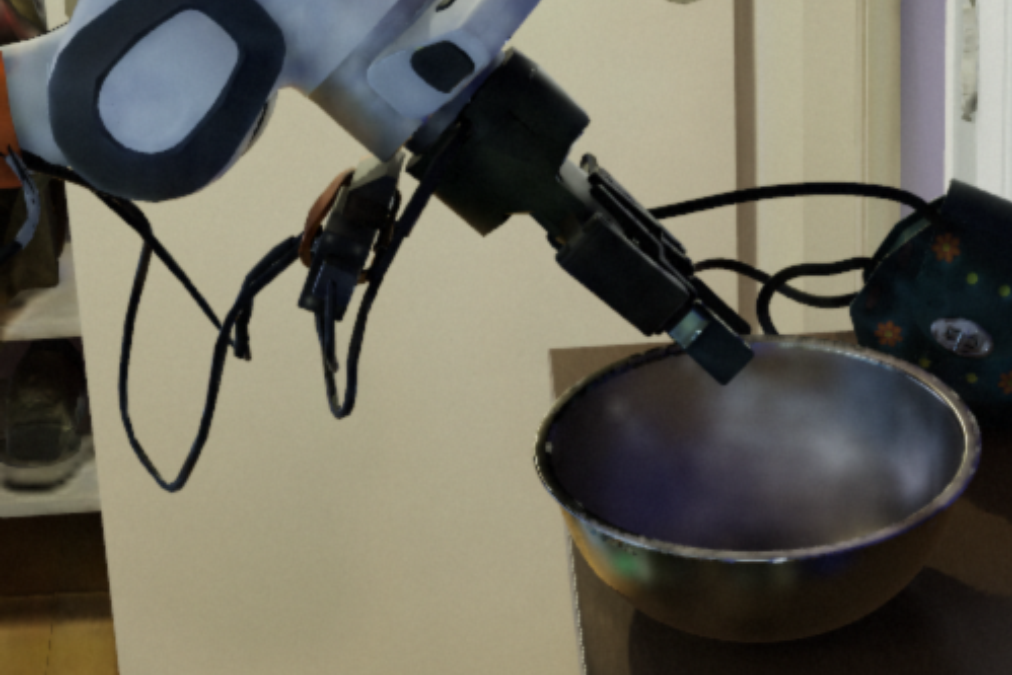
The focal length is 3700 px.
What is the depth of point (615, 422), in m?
1.694
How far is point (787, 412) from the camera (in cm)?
171.7
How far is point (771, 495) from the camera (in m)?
1.713
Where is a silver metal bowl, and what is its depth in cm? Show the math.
Pixel: (688, 463)
Edge pixels: (546, 488), (964, 488)
Size in the image = 964 − 546 = 418 px
Physical size ≈ 18.0 cm
Distance = focal length × physical size ÷ size in the image = 3700 × 18.0 ÷ 418 = 159.3 cm
